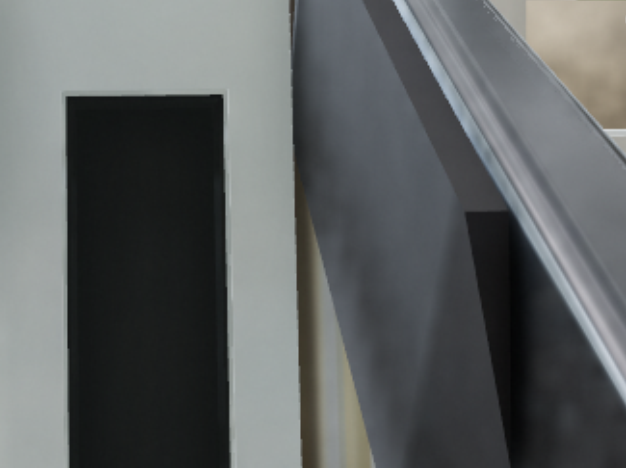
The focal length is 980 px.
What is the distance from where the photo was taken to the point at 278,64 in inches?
3.53

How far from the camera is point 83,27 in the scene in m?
0.09

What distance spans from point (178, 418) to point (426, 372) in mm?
54

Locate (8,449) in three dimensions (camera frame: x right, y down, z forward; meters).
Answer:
(-0.027, 0.019, 0.086)

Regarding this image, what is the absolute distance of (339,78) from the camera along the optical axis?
0.07 metres

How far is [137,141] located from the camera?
9.9 centimetres

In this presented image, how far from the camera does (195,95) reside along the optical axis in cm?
9.1

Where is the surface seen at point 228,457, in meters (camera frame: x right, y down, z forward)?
(-0.008, 0.020, 0.093)

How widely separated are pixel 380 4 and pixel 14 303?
44 mm

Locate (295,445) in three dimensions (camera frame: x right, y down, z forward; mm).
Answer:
(-2, 19, 91)

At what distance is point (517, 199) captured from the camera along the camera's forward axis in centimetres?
4.5

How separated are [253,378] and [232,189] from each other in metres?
0.02

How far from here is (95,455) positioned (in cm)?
9.9

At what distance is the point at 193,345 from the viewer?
0.329 ft

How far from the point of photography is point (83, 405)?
0.10m
